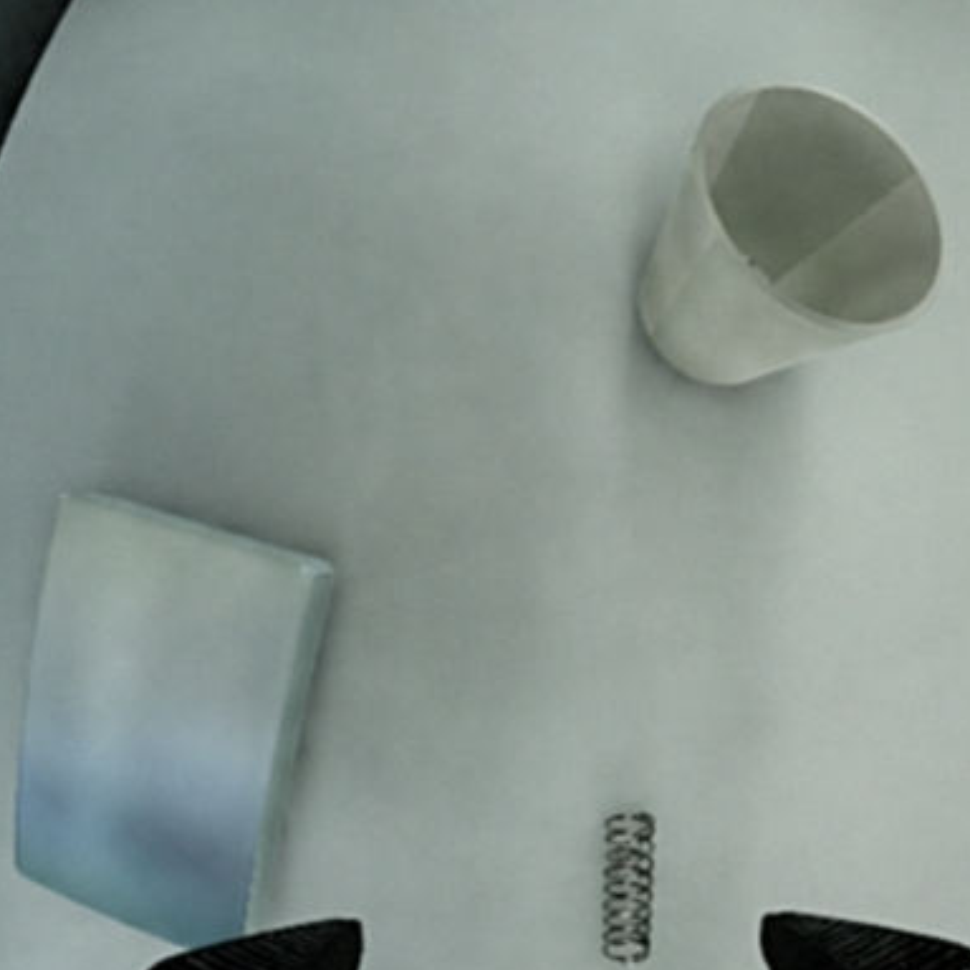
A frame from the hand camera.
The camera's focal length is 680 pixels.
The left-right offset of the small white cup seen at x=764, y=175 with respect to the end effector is 60 mm to the right.
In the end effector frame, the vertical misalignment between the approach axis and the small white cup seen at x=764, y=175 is 198 mm up.
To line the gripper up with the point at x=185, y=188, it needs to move 129 mm to the left.
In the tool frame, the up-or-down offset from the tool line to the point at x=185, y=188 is 217 mm up.
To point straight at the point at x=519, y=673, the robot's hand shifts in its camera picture up.
